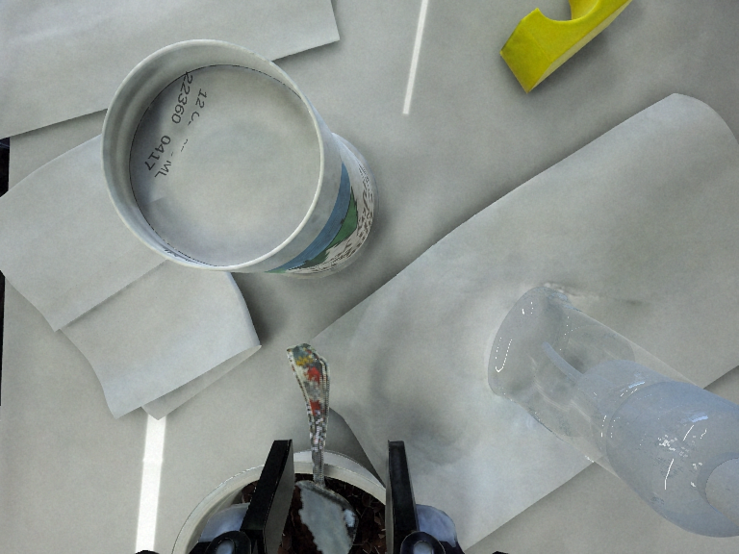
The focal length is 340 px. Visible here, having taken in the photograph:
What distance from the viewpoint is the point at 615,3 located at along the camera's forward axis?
0.177m

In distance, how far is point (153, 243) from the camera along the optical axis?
0.304 ft

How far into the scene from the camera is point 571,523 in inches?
9.64

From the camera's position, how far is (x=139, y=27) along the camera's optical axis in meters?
0.205

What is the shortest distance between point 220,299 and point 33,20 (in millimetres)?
203

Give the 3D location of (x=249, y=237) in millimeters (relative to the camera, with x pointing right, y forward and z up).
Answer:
(-36, 100, 12)

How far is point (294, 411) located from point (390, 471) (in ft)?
0.464

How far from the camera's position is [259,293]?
231 mm

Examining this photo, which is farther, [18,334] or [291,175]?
[18,334]

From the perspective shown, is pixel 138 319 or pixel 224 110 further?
pixel 138 319

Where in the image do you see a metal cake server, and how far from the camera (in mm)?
(328,515), 207 mm

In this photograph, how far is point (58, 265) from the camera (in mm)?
209

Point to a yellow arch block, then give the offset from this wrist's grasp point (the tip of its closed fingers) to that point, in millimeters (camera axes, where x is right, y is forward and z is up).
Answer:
(556,41), offset (112, 46, 200)

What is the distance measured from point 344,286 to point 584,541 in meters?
0.258

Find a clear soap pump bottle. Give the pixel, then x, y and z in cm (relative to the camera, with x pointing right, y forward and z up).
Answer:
(559,345), at (9.1, 16.0, -3.3)

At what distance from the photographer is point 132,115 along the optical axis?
0.094 m

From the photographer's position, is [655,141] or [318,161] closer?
[318,161]

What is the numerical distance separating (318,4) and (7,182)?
33.3 cm

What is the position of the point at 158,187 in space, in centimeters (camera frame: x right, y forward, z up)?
(-6.3, 9.9, 2.7)

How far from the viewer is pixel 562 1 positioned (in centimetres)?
20.7
